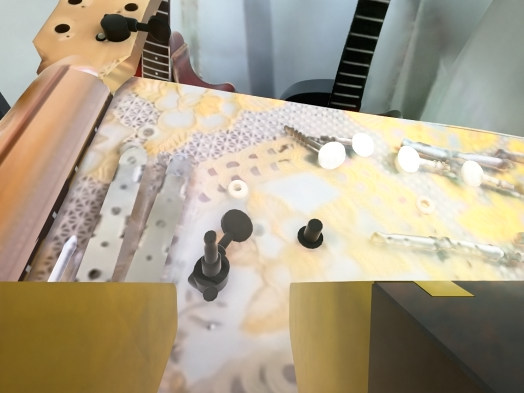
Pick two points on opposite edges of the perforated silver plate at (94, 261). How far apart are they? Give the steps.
Actual size ~ 1.6 cm
Opposite edges: (100, 211), (128, 222)
Size in pixels = sqrt((128 - 100)**2 + (222 - 211)**2) = 30 px
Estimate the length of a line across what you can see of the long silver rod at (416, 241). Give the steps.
Actual size ~ 3.9 cm
Opposite edges: (371, 236), (443, 244)
Size in pixels = sqrt((443 - 371)**2 + (244 - 236)**2) = 72 px
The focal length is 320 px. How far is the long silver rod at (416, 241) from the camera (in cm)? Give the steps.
Depth = focal length * actual size / size in pixels = 320 * 3.9 / 72 = 17.3 cm
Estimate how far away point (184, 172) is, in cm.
18.0
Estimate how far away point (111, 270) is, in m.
0.143
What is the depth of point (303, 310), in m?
0.066
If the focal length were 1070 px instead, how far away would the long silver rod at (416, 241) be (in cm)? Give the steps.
Depth = focal length * actual size / size in pixels = 1070 * 3.9 / 72 = 58.0 cm
